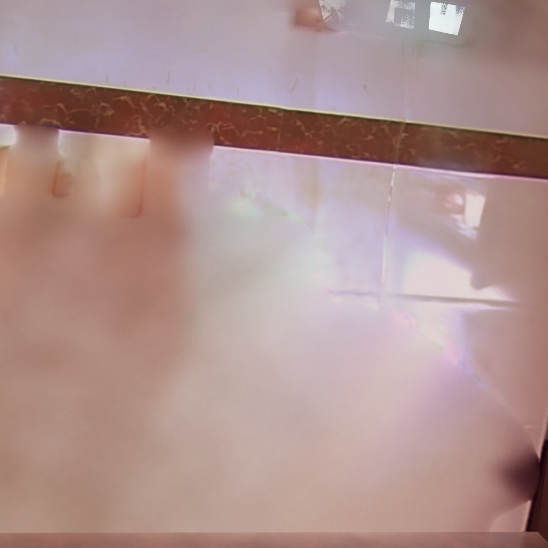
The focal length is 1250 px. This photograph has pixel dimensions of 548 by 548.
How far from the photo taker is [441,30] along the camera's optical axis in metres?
2.679

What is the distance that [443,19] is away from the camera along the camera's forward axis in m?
2.673

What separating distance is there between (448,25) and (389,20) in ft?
0.457

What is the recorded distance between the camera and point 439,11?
2.664 metres

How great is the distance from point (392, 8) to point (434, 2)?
0.319 ft

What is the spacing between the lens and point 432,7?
8.716ft

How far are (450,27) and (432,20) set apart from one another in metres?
0.047

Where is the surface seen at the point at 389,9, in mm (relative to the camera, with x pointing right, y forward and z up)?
(244, 2629, 557)

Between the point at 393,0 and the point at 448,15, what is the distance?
134mm

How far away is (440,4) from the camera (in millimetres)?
2660

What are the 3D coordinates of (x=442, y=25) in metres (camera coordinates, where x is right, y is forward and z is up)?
(0.361, 2.676, 0.533)

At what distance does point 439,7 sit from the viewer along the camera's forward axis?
2661 mm

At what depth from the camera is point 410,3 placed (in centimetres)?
263.9

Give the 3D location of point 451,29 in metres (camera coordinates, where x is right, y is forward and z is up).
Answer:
(0.383, 2.685, 0.527)

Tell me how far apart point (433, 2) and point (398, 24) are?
8.8 cm

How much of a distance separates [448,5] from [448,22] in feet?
0.119

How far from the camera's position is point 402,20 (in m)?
2.645

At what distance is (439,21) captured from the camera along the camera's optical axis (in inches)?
105.16
